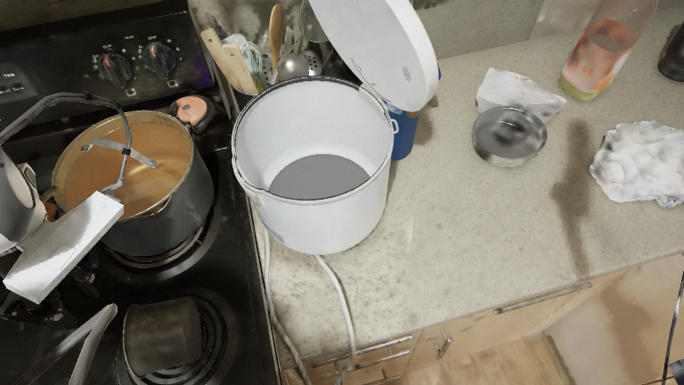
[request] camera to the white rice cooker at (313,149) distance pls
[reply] It's 914 mm away.
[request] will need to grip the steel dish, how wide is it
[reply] Best guess: 147 mm.
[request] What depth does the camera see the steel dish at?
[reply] It's 942 mm away.
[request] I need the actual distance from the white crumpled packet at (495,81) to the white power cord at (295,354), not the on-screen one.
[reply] Roughly 687 mm in a straight line.
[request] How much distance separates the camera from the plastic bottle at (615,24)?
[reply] 815 mm, roughly.
